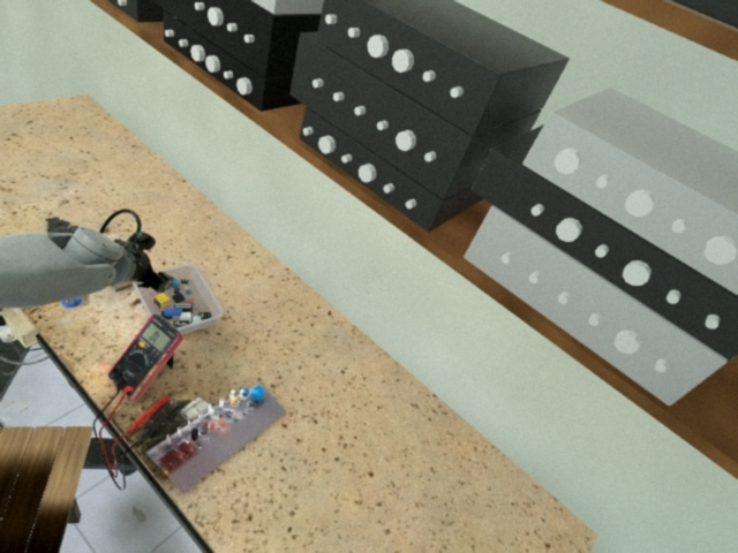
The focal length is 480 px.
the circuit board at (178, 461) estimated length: 27.1 cm.
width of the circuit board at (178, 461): 11.3 cm.
